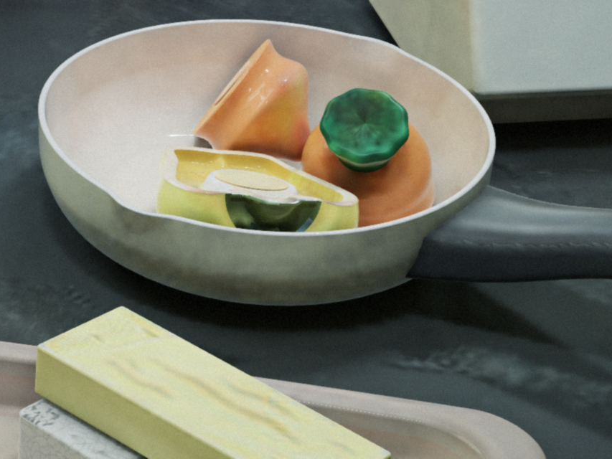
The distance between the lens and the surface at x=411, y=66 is 61.4 cm.
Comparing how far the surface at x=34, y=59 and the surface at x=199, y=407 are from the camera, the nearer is the surface at x=199, y=407.
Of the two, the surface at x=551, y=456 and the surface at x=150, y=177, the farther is the surface at x=150, y=177.
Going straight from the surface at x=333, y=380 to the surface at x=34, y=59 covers 18.0 cm.
